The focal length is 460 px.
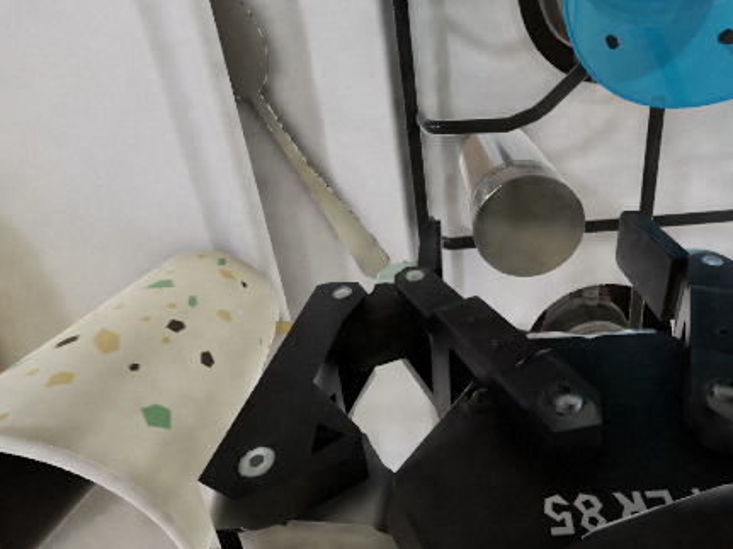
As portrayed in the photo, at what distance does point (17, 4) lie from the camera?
0.591 ft

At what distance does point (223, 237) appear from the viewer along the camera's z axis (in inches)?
8.72

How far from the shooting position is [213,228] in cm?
21.9

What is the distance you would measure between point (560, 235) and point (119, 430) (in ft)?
0.49

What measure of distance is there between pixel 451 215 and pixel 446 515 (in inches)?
8.47

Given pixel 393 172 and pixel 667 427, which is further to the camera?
pixel 393 172

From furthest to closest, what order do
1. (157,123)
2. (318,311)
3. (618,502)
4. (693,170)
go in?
(693,170)
(157,123)
(318,311)
(618,502)

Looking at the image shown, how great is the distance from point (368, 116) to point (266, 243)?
78mm

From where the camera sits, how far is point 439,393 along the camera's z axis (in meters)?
0.11

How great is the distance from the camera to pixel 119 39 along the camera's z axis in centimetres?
18.1

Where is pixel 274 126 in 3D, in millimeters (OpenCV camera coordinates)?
(-41, -73, 221)

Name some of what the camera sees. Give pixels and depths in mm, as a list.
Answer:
- metal spoon (232, 11): 202 mm

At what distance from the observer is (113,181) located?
21.2 centimetres

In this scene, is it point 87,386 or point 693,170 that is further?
point 693,170

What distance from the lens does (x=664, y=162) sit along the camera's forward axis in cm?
23.2

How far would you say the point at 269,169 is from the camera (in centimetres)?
24.3

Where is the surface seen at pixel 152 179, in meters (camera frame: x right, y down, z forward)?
(-0.087, -0.043, 0.209)

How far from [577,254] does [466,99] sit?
120 mm
